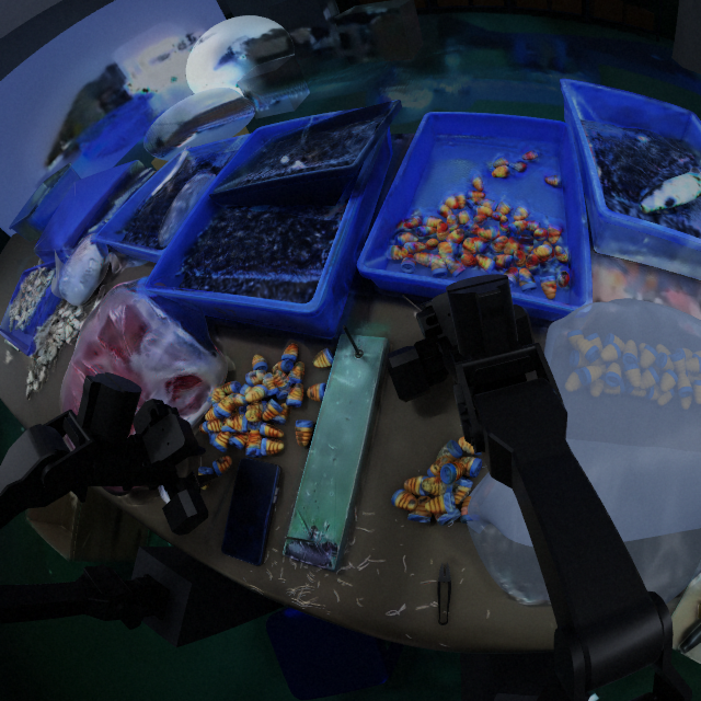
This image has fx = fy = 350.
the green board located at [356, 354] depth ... 508 mm
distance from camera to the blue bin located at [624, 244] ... 441 mm
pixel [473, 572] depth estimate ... 358 mm
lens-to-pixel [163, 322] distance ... 533 mm
